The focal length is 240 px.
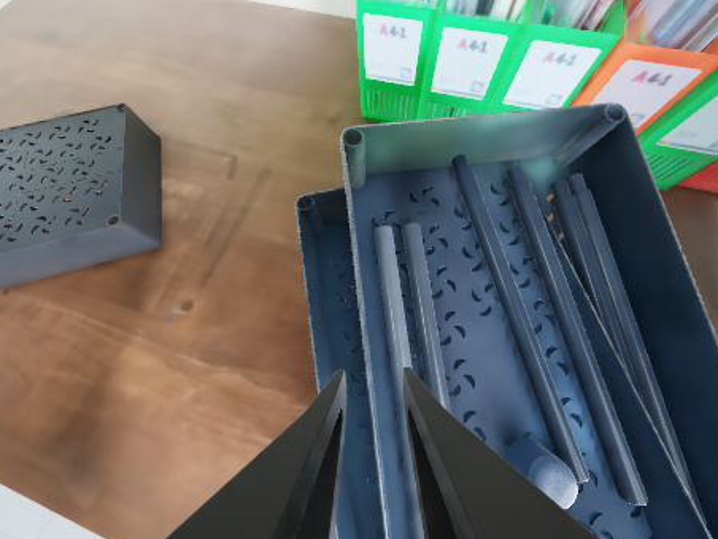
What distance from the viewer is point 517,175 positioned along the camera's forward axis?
21.4cm

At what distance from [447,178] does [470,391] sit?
19.4cm

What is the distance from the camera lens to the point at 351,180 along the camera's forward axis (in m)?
0.221

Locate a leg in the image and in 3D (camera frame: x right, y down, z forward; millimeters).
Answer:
[420, 277], at (53, 7, 192)

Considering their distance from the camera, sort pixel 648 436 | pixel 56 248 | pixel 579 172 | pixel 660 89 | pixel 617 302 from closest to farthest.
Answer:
pixel 648 436 < pixel 617 302 < pixel 579 172 < pixel 660 89 < pixel 56 248

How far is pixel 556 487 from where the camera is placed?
13.9cm

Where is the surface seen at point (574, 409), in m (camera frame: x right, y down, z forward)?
(0.176, 0.114, 0.176)

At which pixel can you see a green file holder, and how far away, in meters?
(547, 58), 0.274 meters

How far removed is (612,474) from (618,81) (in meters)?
0.394

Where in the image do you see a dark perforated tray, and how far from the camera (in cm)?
[129, 182], 34.6 cm

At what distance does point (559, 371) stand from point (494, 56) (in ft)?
1.160

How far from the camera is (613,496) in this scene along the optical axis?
160mm

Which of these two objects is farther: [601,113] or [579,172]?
[579,172]

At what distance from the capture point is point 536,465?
0.482ft

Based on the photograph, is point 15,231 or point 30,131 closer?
point 15,231

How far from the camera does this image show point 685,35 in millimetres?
231

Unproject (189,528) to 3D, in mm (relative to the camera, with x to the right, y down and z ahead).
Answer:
(-27, 42, 38)

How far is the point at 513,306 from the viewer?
0.604 feet

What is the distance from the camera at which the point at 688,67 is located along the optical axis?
0.767 ft

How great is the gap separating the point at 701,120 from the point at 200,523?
51.4cm
